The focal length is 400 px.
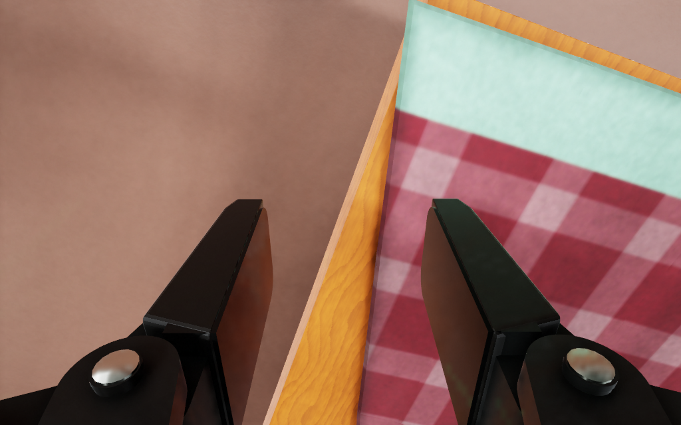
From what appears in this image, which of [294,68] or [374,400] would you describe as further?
[294,68]

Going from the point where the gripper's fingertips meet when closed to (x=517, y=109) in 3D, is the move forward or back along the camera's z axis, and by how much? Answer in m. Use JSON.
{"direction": "forward", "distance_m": 0.029}

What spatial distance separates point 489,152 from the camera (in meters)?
0.12

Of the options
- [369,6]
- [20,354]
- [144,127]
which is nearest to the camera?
[369,6]

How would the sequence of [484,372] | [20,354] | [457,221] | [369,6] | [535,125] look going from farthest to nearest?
[20,354]
[369,6]
[535,125]
[457,221]
[484,372]

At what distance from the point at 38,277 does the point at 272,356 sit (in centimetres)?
16.7

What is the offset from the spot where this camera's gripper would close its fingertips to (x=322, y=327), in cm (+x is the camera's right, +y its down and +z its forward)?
(-0.8, 4.0, 7.3)

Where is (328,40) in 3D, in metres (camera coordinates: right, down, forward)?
(-0.006, -0.086, 0.201)

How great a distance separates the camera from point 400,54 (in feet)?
0.42

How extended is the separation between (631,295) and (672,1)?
14.9 cm

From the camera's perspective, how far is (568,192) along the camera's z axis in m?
0.13

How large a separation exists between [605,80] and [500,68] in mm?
30

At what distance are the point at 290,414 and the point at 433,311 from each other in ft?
0.45

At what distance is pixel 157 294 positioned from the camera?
275 mm

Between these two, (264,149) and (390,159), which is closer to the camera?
(390,159)

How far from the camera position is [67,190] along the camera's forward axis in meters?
0.24

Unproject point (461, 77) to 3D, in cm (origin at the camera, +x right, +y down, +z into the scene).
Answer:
(3.4, -3.8, 11.3)

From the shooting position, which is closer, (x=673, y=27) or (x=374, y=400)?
(x=374, y=400)

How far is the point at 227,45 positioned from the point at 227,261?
172 mm

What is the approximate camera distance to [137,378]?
0.136 ft

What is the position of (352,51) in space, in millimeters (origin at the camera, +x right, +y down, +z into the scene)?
(6, -82, 204)

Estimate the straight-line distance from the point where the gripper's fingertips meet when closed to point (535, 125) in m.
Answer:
0.07

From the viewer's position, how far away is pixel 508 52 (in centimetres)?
11.0

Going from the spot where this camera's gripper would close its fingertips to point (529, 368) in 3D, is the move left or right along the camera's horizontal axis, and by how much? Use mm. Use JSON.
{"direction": "right", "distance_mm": 19}

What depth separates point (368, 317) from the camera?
0.16 meters

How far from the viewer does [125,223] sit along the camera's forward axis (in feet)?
0.82
